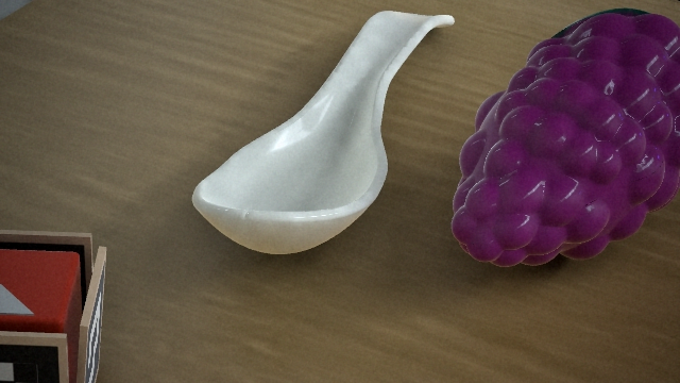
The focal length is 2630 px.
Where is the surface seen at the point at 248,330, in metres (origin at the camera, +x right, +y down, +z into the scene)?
(-0.019, 0.029, 0.544)

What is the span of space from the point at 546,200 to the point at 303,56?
12.5cm

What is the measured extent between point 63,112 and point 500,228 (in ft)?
0.436

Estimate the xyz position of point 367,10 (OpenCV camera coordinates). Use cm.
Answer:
(0.7, -4.6, 67.0)

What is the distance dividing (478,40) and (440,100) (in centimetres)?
3.3

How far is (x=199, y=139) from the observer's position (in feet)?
2.008

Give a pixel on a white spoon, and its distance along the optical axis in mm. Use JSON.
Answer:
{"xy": [310, 181], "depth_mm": 588}

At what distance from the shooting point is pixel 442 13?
2.196ft

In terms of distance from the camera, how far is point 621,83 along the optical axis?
0.553m

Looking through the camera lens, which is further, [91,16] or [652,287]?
[91,16]

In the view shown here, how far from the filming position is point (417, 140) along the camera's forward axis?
24.13 inches

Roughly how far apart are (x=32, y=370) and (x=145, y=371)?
0.043m

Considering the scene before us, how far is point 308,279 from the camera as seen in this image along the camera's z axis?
22.10 inches

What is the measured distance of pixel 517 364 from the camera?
0.535 m

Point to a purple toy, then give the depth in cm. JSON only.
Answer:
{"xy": [558, 153], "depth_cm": 54.2}

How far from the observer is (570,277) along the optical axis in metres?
0.564

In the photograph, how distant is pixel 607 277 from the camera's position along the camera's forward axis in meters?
0.564

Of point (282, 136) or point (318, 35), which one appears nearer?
point (282, 136)
